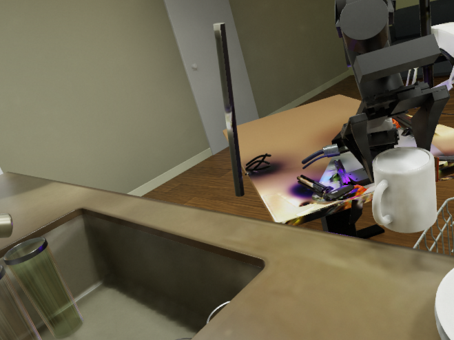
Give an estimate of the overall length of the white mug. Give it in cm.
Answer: 12.3 cm
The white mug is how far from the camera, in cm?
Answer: 51.0 cm
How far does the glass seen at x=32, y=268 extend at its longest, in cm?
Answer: 25.9 cm
